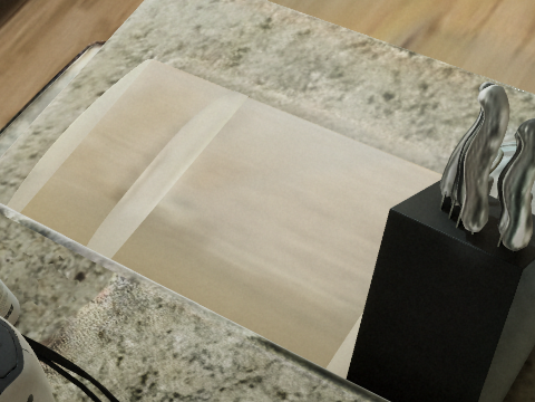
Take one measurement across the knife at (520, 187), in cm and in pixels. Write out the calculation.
Real span: about 11.1 cm
Opposite edges: (509, 248), (534, 117)
Span in pixels = sqrt((534 - 509)^2 + (248 - 117)^2) = 133 px
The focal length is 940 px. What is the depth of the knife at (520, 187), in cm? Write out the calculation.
Depth = focal length * real span / span in pixels = 940 * 11.1 / 133 = 78.5 cm
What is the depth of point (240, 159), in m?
1.105
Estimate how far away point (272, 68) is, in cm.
120.6
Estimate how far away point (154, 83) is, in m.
1.187
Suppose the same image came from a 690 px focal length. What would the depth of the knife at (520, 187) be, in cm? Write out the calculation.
Depth = focal length * real span / span in pixels = 690 * 11.1 / 133 = 57.6 cm
